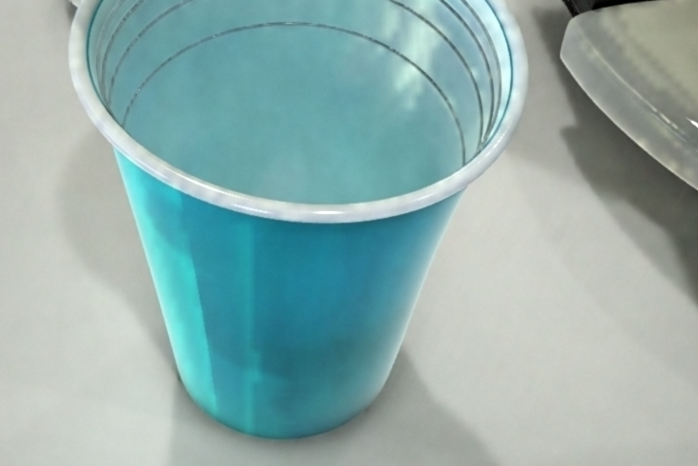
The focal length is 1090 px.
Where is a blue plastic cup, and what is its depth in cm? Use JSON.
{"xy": [274, 110], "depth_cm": 29.3}
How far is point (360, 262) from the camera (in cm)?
22.7
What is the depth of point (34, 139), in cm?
35.6
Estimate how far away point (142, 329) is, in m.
0.32
